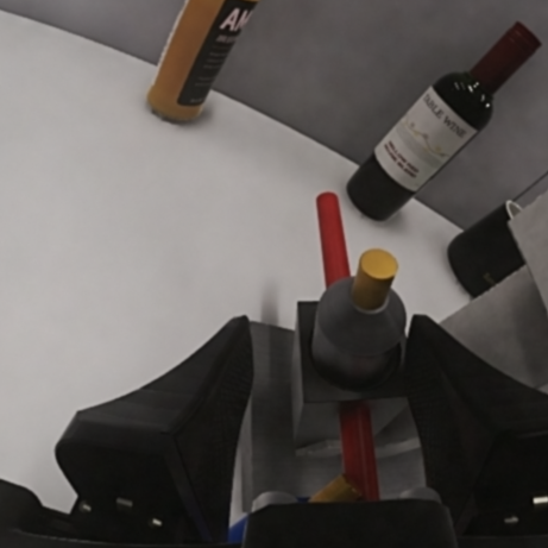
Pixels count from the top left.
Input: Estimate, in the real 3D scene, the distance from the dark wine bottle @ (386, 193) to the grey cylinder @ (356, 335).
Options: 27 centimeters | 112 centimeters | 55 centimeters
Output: 27 centimeters
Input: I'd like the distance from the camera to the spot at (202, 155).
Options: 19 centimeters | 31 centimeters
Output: 31 centimeters
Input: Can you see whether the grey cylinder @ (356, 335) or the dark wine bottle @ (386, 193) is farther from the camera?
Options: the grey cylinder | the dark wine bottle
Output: the dark wine bottle
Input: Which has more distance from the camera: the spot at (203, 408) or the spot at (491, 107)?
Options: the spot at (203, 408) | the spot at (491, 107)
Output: the spot at (491, 107)
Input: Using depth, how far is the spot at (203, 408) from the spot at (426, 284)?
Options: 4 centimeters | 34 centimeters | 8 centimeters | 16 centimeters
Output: 34 centimeters
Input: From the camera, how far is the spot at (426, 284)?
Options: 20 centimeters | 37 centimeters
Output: 37 centimeters
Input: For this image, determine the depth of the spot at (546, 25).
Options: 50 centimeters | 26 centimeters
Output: 26 centimeters
